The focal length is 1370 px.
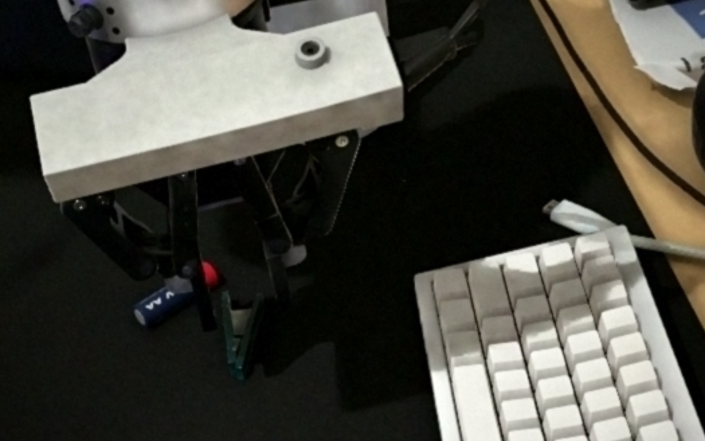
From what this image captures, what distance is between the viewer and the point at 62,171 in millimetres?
482

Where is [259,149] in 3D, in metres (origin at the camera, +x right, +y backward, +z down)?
(-0.034, -0.502, -0.026)

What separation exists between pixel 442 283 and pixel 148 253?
0.17m

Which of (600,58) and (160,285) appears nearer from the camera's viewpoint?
(160,285)

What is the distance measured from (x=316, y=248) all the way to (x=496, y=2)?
0.933 feet

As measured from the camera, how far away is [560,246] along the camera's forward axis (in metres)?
0.72

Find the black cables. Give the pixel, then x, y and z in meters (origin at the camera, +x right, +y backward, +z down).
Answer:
(547, 8), at (0.137, -0.967, -0.149)

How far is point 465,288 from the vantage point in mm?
711

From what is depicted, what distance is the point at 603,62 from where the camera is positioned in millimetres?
916

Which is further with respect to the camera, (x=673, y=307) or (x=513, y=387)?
(x=673, y=307)

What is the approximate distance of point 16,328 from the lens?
76.9cm

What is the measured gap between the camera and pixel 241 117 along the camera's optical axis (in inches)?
19.29

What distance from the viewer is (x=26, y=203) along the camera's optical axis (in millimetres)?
859

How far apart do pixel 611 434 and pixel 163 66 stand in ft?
0.87

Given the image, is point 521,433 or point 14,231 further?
point 14,231

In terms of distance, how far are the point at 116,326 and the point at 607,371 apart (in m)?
0.28

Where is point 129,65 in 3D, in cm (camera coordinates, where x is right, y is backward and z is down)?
(-8.4, -51.3, -5.8)

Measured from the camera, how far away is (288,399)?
0.70 meters
